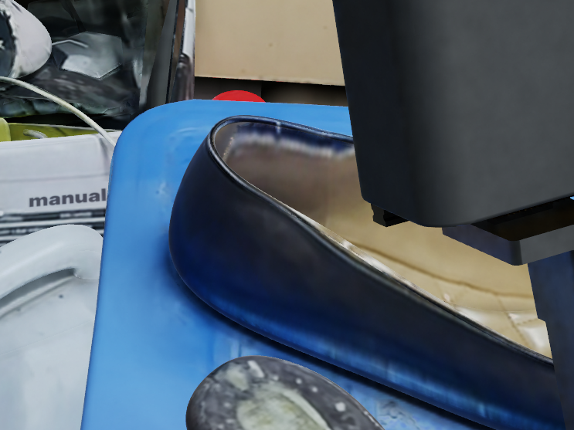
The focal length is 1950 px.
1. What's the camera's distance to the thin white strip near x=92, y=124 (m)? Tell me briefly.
About 1.140 meters from the camera.
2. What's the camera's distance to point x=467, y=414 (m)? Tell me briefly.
About 0.706 meters from the camera.
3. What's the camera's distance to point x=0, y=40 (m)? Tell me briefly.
About 1.216 meters from the camera.
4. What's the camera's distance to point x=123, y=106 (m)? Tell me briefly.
About 1.283 meters from the camera.
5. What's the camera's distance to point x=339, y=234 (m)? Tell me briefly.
About 0.768 meters from the camera.
